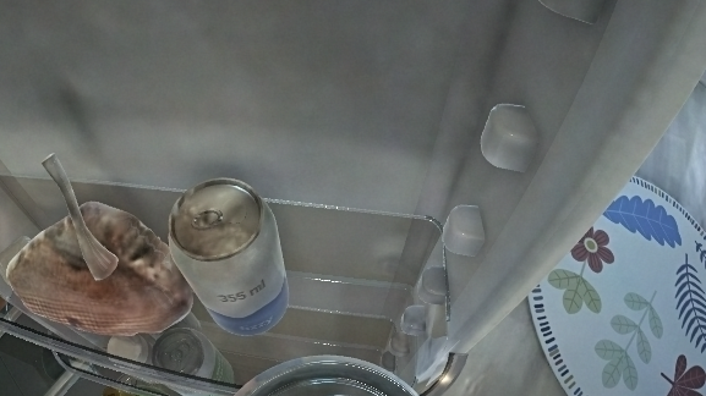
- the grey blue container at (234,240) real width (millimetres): 62
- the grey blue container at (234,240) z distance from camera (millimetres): 213
